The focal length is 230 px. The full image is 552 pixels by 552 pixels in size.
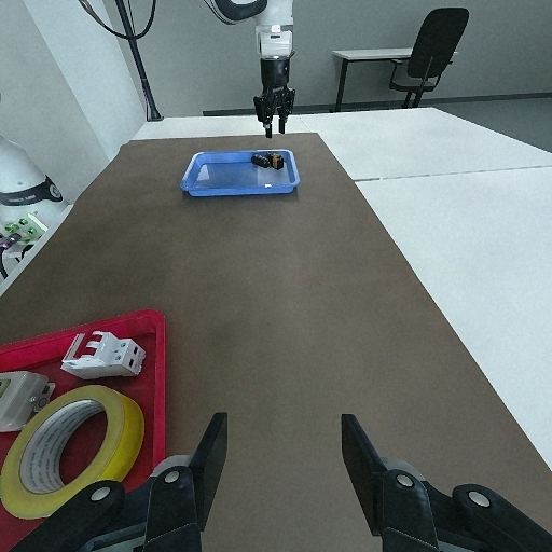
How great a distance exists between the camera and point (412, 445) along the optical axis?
10.71 inches

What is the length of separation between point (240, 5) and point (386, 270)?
60.7 centimetres

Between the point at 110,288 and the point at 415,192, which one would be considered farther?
the point at 415,192

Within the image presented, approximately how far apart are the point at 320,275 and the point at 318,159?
1.827ft

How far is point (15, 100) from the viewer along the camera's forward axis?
1.087 meters

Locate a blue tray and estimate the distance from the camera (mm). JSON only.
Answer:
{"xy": [233, 179], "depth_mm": 704}

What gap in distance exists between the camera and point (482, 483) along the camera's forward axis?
0.249m

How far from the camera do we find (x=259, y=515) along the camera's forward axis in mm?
236

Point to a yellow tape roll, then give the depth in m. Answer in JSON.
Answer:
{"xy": [44, 495], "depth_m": 0.209}

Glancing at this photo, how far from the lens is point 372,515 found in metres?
0.076

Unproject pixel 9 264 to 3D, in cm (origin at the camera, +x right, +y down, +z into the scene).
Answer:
(-115.3, -4.9, 98.0)

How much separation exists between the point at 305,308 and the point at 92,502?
354mm

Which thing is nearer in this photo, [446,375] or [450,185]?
[446,375]

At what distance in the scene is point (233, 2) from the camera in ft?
1.487

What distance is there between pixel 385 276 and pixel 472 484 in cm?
41.3

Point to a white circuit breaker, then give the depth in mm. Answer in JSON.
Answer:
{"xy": [106, 347], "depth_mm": 291}

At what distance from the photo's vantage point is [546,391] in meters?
0.310

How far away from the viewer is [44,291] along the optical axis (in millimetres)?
436

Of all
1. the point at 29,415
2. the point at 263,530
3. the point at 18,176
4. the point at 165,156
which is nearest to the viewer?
the point at 263,530

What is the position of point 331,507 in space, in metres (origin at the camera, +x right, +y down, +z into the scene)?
(0.059, 0.244, 0.239)
